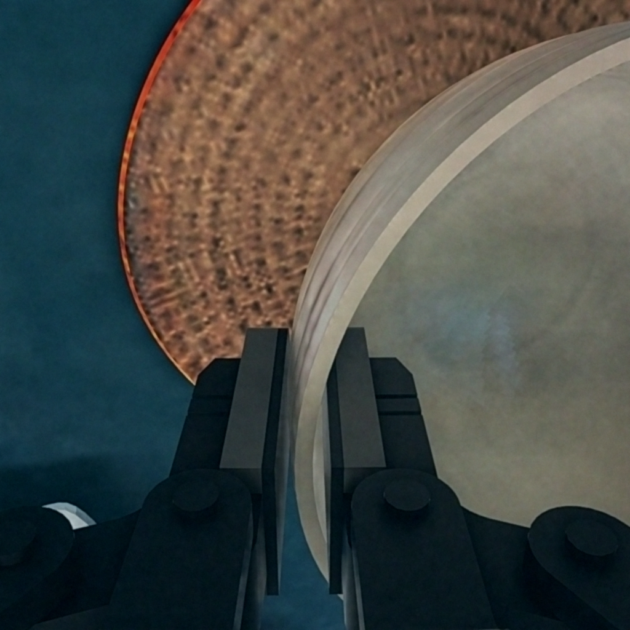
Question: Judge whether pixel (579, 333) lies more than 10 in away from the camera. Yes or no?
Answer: no

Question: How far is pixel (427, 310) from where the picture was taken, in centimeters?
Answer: 15.7 cm

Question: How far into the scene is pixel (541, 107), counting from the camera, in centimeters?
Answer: 13.5 cm

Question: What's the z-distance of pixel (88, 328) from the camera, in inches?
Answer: 7.2 in

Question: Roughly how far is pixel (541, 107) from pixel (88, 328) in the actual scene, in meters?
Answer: 0.118 m

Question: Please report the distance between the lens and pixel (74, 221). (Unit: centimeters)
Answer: 16.8 cm

